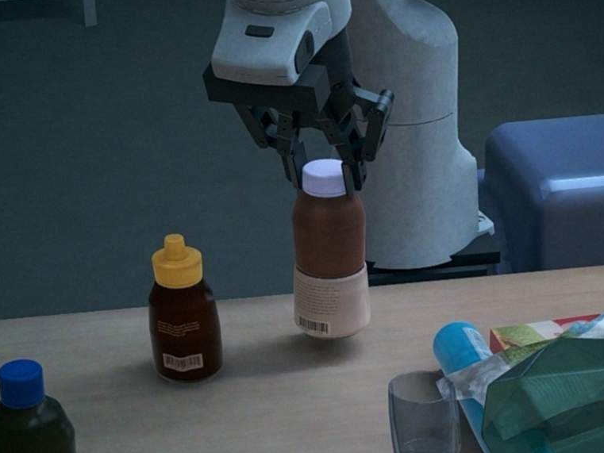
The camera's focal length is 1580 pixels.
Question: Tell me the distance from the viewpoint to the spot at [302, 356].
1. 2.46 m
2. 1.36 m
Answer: 2.

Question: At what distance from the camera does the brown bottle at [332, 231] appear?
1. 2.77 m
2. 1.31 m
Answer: 2.

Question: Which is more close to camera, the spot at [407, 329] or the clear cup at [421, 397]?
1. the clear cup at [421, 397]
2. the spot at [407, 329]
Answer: 1.

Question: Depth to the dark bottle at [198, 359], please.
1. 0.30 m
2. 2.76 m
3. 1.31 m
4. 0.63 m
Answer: 3.

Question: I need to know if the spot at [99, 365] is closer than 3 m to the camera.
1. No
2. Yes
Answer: 2.

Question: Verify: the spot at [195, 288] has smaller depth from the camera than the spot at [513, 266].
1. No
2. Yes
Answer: 2.

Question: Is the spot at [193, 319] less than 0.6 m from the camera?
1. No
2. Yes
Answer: 1.

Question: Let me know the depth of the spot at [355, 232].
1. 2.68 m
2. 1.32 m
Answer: 2.

